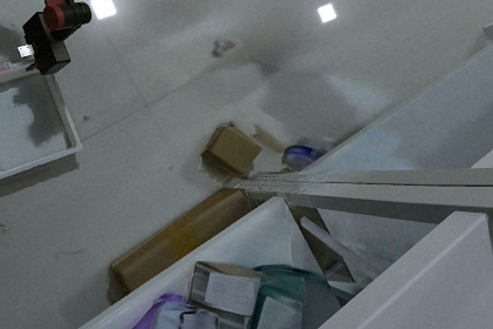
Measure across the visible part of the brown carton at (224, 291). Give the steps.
Actual span ≈ 9.5 cm
Endpoints: (220, 311), (229, 267)
Apparent span = √((229 − 220)² + (311 − 267)²) = 45 px
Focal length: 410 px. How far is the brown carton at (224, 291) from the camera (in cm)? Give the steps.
Depth = focal length × actual span / apparent span = 410 × 9.5 / 45 = 86.6 cm
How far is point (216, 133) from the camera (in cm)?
137.3
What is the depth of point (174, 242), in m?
1.239
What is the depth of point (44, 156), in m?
1.242
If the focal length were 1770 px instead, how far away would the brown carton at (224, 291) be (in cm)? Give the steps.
Depth = focal length × actual span / apparent span = 1770 × 9.5 / 45 = 373.7 cm
